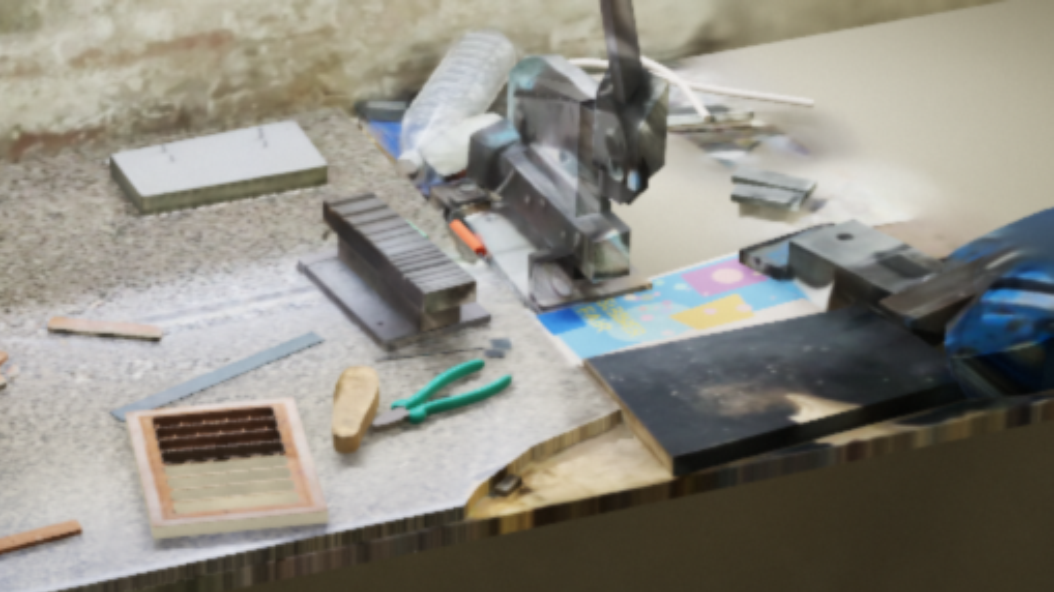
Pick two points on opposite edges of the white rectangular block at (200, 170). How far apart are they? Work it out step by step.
Actual size ≈ 23.5 cm
Endpoints: (118, 185), (316, 151)
Size in pixels = sqrt((316 - 118)^2 + (185 - 151)^2) = 201 px
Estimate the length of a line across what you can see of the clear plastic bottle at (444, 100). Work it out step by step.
Actual size ≈ 6.7 cm
Endpoints: (424, 86), (468, 117)
Size in pixels = sqrt((468 - 424)^2 + (117 - 86)^2) = 54 px
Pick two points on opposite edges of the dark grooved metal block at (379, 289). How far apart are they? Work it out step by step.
Actual size ≈ 12.4 cm
Endpoints: (352, 319), (428, 238)
Size in pixels = sqrt((428 - 352)^2 + (319 - 238)^2) = 111 px
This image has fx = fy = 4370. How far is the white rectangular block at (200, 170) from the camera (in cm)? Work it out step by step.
Distance from the camera = focal length * actual size / size in pixels = 4370 * 23.5 / 201 = 510.9 cm
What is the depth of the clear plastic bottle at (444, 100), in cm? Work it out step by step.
Distance from the camera = focal length * actual size / size in pixels = 4370 * 6.7 / 54 = 542.2 cm
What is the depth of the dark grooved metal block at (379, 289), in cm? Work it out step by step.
Distance from the camera = focal length * actual size / size in pixels = 4370 * 12.4 / 111 = 488.2 cm
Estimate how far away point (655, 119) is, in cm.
471.5
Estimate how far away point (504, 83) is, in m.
5.260
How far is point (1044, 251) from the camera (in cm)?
473.3
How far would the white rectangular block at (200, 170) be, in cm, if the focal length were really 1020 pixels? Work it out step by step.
Distance from the camera = focal length * actual size / size in pixels = 1020 * 23.5 / 201 = 119.3 cm
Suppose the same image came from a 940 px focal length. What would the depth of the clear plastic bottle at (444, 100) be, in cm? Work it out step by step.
Distance from the camera = focal length * actual size / size in pixels = 940 * 6.7 / 54 = 116.6 cm
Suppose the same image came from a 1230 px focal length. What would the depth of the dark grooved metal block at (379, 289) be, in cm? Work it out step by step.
Distance from the camera = focal length * actual size / size in pixels = 1230 * 12.4 / 111 = 137.4 cm
